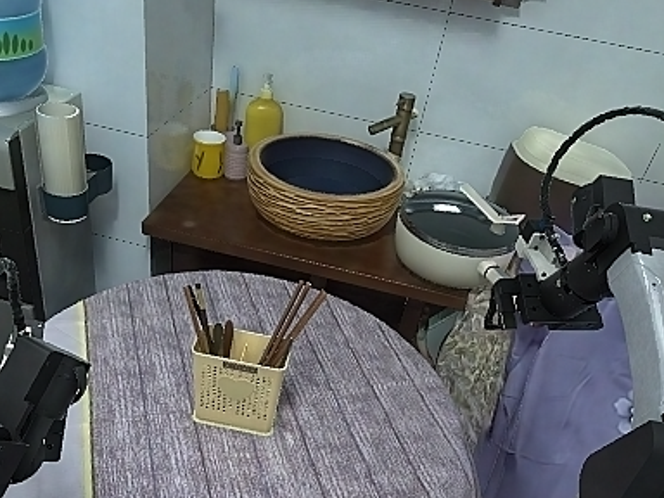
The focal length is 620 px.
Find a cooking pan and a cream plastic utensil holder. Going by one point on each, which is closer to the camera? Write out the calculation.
Cooking pan: at (436, 268), depth ~ 140.0 cm
Cream plastic utensil holder: at (241, 348), depth ~ 100.4 cm
Compare the depths: 100.4 < 140.0
Closer: cream plastic utensil holder
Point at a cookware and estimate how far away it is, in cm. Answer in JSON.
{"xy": [445, 225], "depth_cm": 140.1}
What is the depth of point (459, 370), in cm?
151.2
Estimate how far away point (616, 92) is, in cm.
155.2
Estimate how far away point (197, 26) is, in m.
1.576
